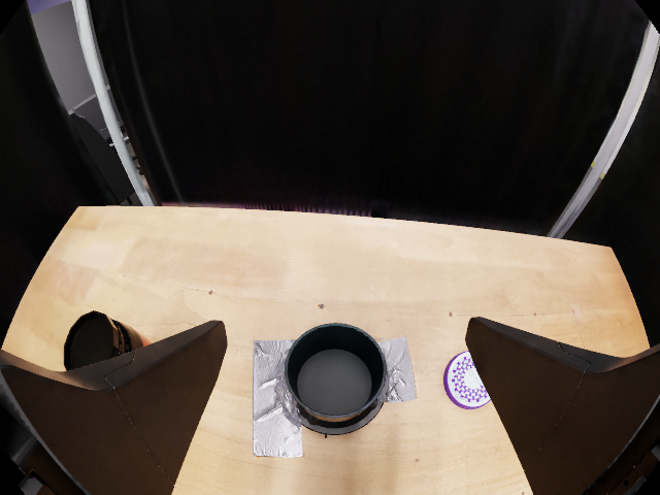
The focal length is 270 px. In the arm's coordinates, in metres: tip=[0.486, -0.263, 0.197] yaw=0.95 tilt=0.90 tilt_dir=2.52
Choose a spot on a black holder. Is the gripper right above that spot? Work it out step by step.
Black holder: at (324, 367)
Spot straight below the gripper: (336, 399)
Offset right in the image ≈ -0.012 m
Offset up in the image ≈ 0.033 m
Image right, in the arm's axes = (cos(yaw), sin(yaw)) = (cos(0.95), sin(0.95)) = (0.582, 0.813)
Image up, in the arm's axes = (-sin(yaw), cos(yaw)) = (-0.813, 0.582)
Move = offset right × image right + offset up × image up = -0.012 × (0.582, 0.813) + 0.033 × (-0.813, 0.582) = (-0.034, 0.009) m
Goal = tip + move = (0.486, -0.263) + (-0.034, 0.009) = (0.452, -0.254) m
Distance to move = √((-0.034)² + 0.009²) = 0.035 m
Lined up (within 0.02 m)? 0.035 ≥ 0.02, so no
